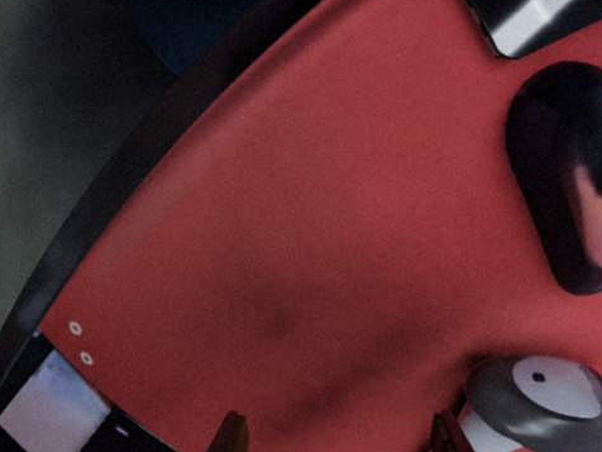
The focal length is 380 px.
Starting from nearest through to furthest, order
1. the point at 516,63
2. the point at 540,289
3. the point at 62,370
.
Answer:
the point at 516,63
the point at 540,289
the point at 62,370

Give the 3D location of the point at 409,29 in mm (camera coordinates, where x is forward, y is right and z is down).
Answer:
(140, 45, -82)

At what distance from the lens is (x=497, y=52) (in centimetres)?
13.2

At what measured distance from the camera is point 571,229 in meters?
0.135

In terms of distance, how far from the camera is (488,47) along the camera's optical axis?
13.6 centimetres

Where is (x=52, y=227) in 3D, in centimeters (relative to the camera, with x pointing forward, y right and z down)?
(110.6, -84.7, 2.5)

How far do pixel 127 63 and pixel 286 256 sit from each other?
40.17 inches

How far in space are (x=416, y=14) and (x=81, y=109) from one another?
1.141 metres

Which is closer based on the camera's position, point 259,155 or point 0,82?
point 259,155

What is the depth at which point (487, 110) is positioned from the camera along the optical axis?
0.146 m

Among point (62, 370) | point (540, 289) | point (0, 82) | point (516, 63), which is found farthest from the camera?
point (0, 82)

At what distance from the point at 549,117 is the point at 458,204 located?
0.057 m

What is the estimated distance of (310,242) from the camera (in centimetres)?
17.1

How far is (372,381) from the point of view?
0.192 meters

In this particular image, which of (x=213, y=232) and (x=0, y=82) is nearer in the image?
(x=213, y=232)

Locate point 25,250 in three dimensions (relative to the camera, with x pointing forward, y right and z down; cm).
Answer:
(114.7, -101.4, 11.4)

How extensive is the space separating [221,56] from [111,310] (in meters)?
0.161

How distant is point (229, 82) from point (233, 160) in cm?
7.3

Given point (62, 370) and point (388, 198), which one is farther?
point (62, 370)

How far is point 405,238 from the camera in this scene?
16.7 cm

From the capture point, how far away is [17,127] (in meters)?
1.021

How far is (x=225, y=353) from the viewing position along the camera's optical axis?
0.195 metres

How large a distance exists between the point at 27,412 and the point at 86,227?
8.31 inches
